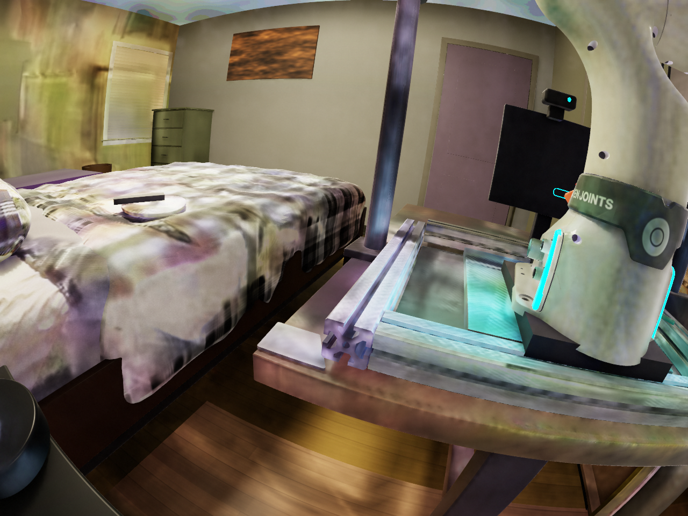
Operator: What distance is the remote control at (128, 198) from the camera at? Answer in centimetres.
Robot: 81.5 centimeters
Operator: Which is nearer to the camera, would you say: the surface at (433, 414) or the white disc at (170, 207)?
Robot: the surface at (433, 414)
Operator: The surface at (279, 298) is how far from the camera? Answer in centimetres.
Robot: 120.3 centimeters
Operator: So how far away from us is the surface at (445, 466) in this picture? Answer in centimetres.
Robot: 87.3 centimeters
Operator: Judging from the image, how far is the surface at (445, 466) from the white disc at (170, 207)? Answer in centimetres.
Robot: 116.6 centimeters
